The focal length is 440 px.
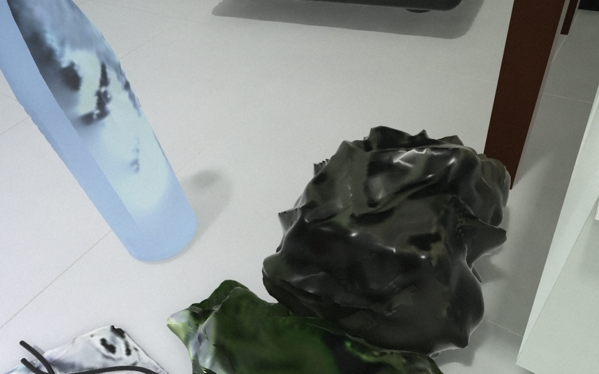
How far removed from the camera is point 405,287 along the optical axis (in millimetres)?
288

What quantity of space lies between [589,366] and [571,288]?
3.6 cm

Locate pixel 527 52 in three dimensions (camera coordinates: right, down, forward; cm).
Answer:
(18.4, -10.8, 35.2)

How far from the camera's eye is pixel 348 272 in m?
0.30

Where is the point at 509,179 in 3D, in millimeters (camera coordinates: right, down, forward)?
(182, -6, 379)

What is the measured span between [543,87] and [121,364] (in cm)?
44.0

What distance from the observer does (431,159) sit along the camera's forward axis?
12.85 inches

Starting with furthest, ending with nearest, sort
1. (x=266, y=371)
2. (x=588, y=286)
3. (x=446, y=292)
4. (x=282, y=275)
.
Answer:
(x=282, y=275)
(x=266, y=371)
(x=446, y=292)
(x=588, y=286)

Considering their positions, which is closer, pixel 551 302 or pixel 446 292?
pixel 551 302

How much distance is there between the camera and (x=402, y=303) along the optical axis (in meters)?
0.29

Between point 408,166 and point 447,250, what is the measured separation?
0.244ft

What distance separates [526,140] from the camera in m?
0.42

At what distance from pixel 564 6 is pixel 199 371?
1.258 ft

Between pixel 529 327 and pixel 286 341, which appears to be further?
pixel 286 341

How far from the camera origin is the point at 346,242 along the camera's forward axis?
0.967ft

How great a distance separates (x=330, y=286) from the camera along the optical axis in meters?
0.31

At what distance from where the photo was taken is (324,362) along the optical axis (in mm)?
298
